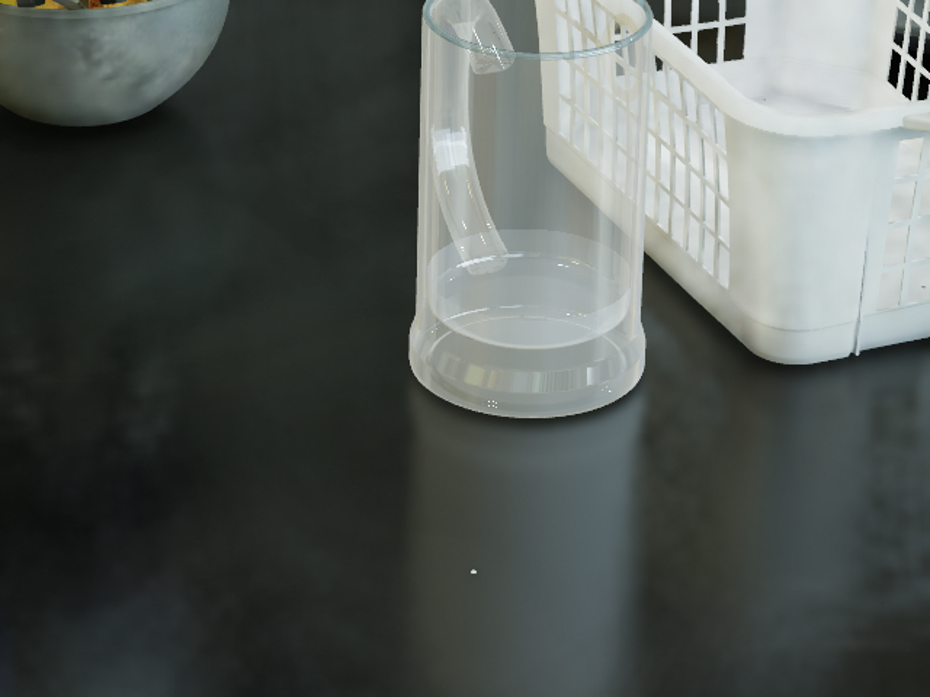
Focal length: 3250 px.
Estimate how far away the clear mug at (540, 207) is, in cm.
123.7
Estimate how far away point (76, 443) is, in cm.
122.5
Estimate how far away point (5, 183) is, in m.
1.428
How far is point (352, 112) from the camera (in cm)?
150.4
